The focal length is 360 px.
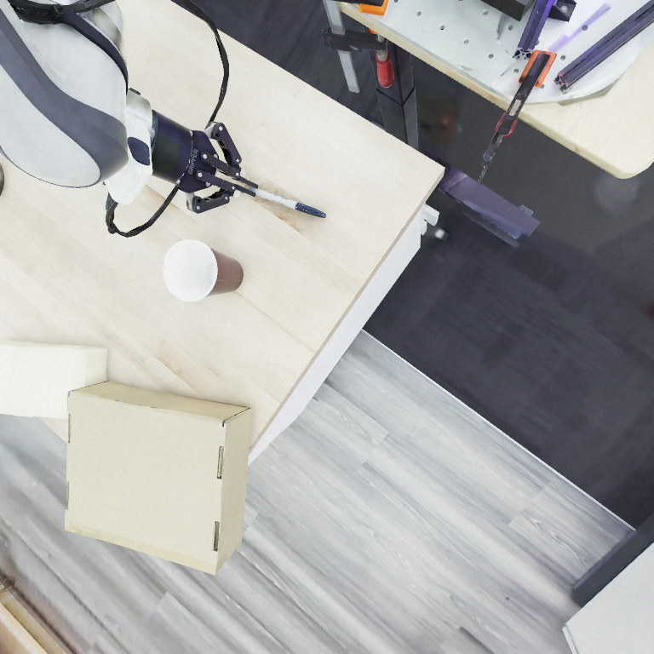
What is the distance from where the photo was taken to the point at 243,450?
24.10 inches

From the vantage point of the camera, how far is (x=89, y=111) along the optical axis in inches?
10.98

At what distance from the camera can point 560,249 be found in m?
1.262

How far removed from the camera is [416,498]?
1.450 m

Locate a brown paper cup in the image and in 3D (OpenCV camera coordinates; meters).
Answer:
[183, 272], at (-0.224, -0.084, 0.566)

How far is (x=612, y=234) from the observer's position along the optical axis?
48.06 inches

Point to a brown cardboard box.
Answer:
(163, 488)

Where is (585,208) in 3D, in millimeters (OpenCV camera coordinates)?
(880, -404, 1235)

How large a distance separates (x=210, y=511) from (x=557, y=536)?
136.9 cm

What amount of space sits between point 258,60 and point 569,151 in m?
1.153

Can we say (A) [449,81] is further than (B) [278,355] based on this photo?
Yes

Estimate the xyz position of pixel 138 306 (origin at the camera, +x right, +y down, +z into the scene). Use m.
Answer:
(-0.350, -0.037, 0.673)

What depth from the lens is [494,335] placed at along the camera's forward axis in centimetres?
133.5

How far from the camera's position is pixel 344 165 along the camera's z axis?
560mm

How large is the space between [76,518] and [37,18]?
0.707m

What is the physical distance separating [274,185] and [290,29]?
127.6 centimetres

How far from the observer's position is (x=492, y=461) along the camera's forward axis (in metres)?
1.368

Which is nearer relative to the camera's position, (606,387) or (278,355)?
(278,355)

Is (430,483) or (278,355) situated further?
(430,483)
